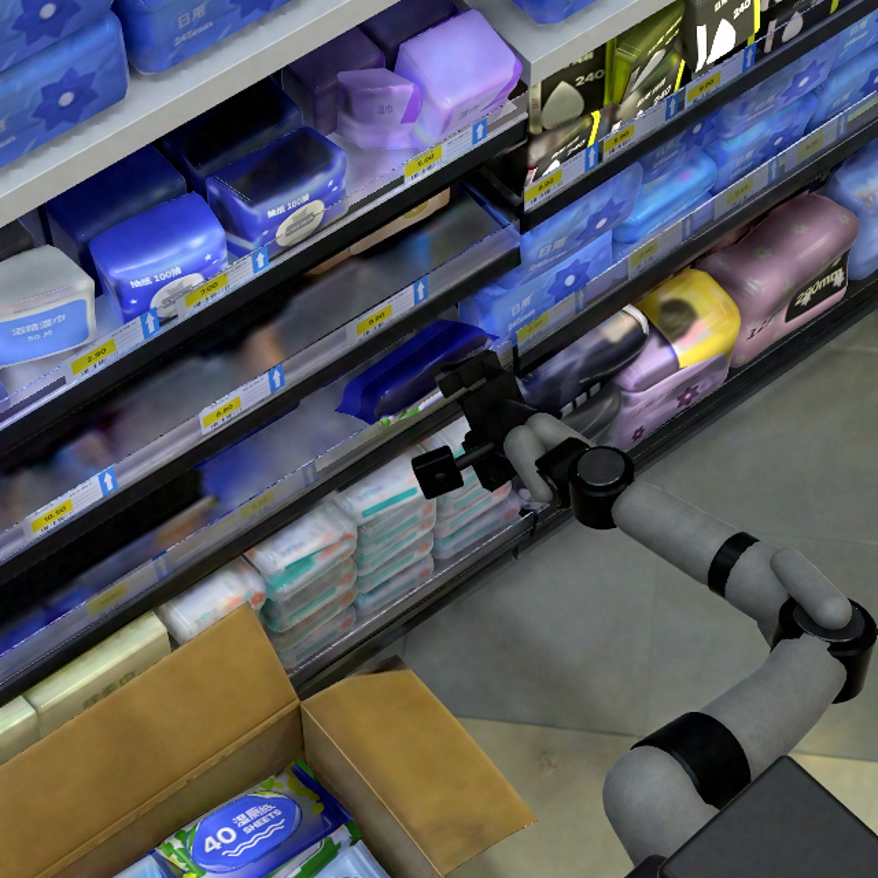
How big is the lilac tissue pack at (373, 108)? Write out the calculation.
True span ≈ 7.8 cm
Edges: (337, 107), (419, 111)
Span in pixels = √((419 − 337)² + (111 − 107)²) = 82 px
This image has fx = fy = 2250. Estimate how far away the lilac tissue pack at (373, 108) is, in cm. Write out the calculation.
Depth = focal length × true span / span in pixels = 2250 × 7.8 / 82 = 214.0 cm
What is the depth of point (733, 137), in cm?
250.7
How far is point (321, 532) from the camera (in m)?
2.434
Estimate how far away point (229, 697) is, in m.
2.354
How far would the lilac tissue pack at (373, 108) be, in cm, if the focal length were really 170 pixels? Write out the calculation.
Depth = focal length × true span / span in pixels = 170 × 7.8 / 82 = 16.2 cm
